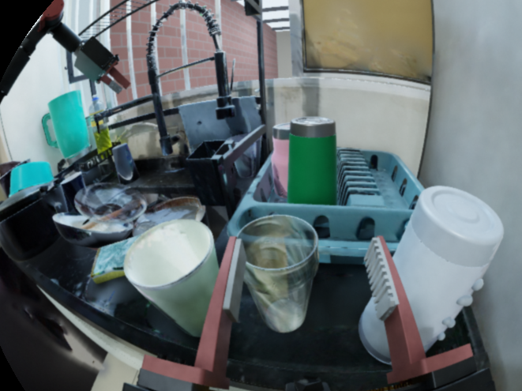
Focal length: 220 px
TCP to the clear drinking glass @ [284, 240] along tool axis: 2.6 inches
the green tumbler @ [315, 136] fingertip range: 8.6 inches
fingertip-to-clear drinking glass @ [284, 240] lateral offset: left by 0.6 inches
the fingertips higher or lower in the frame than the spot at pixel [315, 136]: lower
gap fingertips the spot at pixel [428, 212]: 3.1 inches
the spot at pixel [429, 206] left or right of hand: right
